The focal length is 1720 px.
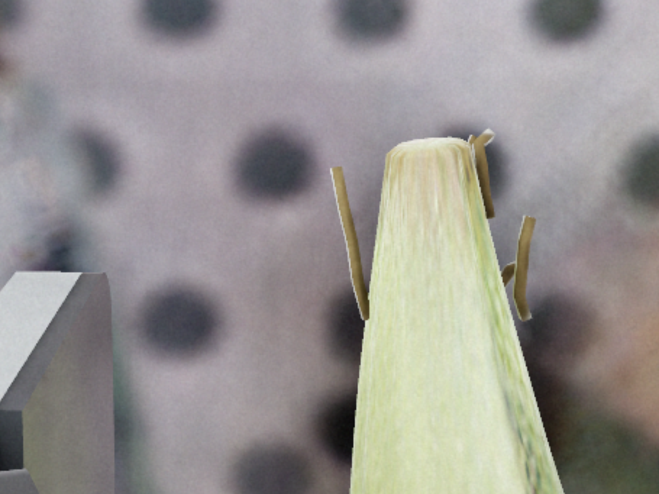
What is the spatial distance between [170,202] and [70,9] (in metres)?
0.019

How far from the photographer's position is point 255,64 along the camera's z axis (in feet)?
0.496

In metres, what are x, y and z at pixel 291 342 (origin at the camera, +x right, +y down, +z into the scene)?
(-0.003, 0.009, 0.156)

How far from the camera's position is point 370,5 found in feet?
0.494

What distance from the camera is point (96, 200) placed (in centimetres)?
15.3

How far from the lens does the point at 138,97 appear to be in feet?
0.497

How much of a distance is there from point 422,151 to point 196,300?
0.139ft

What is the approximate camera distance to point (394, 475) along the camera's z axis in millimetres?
124

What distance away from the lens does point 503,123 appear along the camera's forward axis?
15.3 cm

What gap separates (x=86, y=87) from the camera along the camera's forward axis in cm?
15.1

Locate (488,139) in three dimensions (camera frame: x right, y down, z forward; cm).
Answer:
(1.2, -0.8, 12.4)

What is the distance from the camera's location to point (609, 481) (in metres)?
0.159

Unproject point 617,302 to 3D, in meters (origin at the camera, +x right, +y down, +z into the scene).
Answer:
(0.026, 0.005, 0.156)

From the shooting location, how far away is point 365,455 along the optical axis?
0.127 meters
